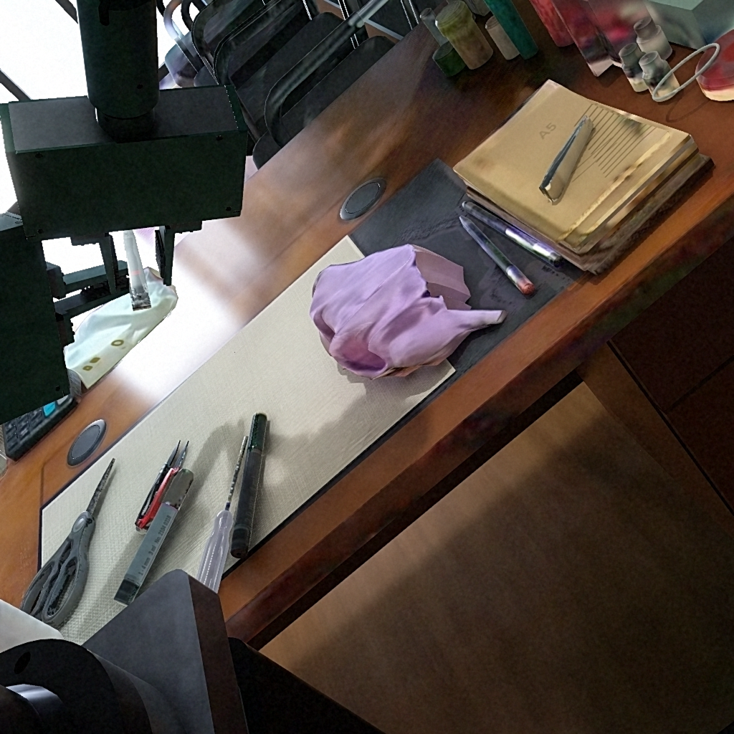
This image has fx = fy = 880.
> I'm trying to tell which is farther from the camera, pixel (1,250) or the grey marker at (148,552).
I'd go with the grey marker at (148,552).
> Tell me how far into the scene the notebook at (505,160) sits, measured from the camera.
Estimated at 29.5 in.
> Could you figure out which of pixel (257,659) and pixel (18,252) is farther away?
My answer is pixel (18,252).
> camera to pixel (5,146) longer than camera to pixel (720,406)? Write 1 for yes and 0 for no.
0
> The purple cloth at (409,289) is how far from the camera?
Roughly 27.5 in from the viewpoint.
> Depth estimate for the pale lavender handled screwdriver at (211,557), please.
Roughly 27.2 in.
